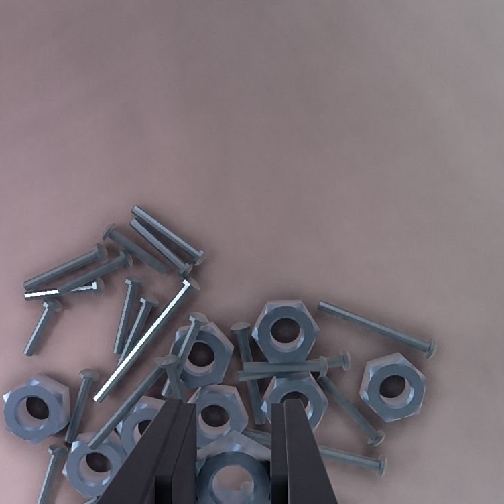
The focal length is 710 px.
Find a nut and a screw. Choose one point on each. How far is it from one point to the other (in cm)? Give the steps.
Nut: pixel (285, 309), depth ≈ 21.1 cm
Screw: pixel (31, 344), depth ≈ 21.8 cm
Offset in the image plane ≈ 7.8 cm
Depth offset = 21.8 - 21.1 = 0.7 cm
Distance = sqrt(offset in the image plane^2 + depth offset^2) = sqrt(7.8^2 + 0.7^2) = 7.8 cm
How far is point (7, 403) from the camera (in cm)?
21.2
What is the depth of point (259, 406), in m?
0.219
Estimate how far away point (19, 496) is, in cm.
22.5
